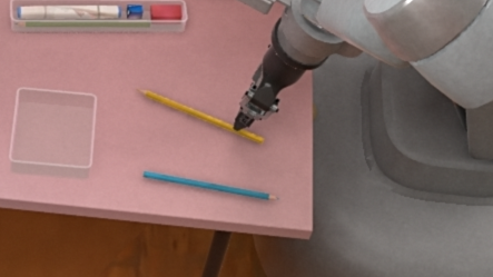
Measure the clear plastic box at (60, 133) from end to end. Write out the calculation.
Physical size ≈ 9.8 cm
Opposite edges: (12, 129), (94, 137)
Size in pixels = sqrt((94 - 12)^2 + (137 - 129)^2) = 82 px
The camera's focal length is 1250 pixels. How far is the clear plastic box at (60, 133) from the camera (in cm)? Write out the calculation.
Depth = focal length * physical size / size in pixels = 1250 * 9.8 / 82 = 149.4 cm
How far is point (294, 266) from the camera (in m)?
1.821
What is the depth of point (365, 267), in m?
1.758
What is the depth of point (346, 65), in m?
1.934
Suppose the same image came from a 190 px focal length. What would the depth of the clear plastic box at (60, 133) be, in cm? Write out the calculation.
Depth = focal length * physical size / size in pixels = 190 * 9.8 / 82 = 22.7 cm
